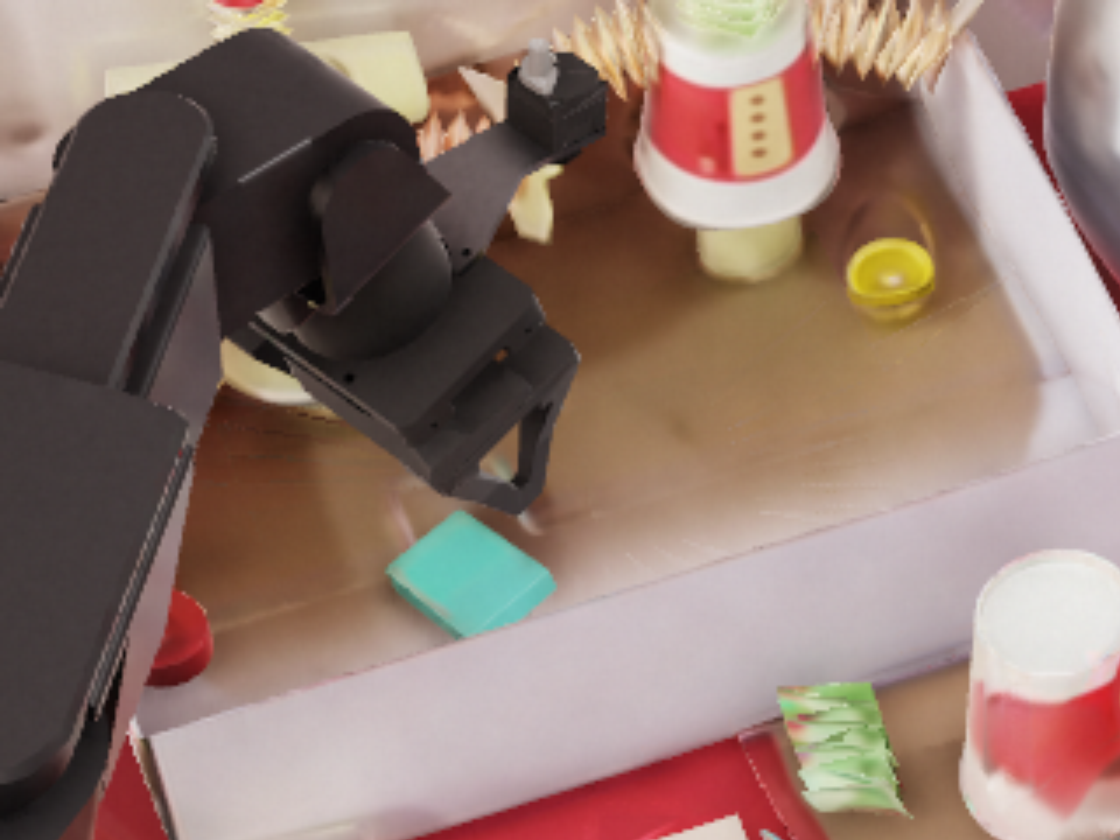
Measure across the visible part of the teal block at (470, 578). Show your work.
True size: about 4.1 cm
Endpoints: (430, 619), (507, 542)
Size in pixels = sqrt((507 - 430)^2 + (619 - 542)^2) = 109 px
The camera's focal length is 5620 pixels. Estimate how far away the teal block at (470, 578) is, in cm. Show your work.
Depth = focal length * true size / size in pixels = 5620 * 4.1 / 109 = 211.4 cm
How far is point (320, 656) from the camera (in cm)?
196.6
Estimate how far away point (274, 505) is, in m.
2.01
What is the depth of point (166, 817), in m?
1.87
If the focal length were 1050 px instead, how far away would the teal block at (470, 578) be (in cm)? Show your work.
Depth = focal length * true size / size in pixels = 1050 * 4.1 / 109 = 39.5 cm
